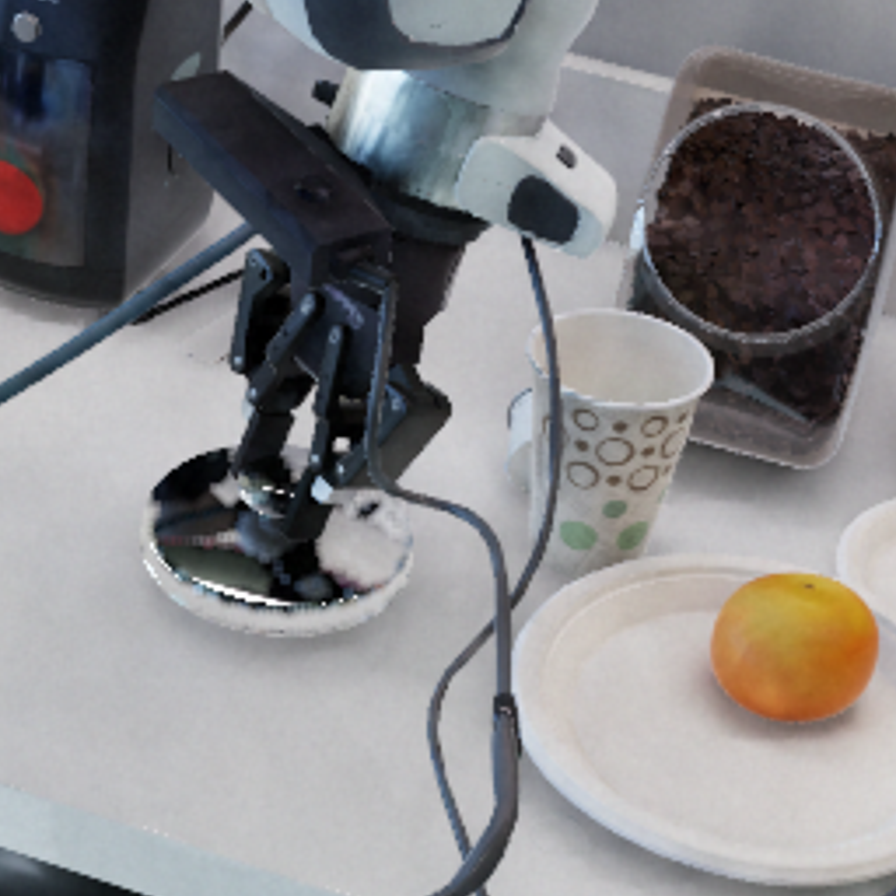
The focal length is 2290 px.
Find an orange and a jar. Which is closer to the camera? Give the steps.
Orange: at (778, 631), depth: about 103.3 cm
Jar: at (736, 166), depth: about 118.8 cm
Compare the depths: 103.3 < 118.8
Closer to the camera: orange
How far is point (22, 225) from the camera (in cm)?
122.7
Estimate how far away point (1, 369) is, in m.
1.22
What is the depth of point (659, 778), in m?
1.02
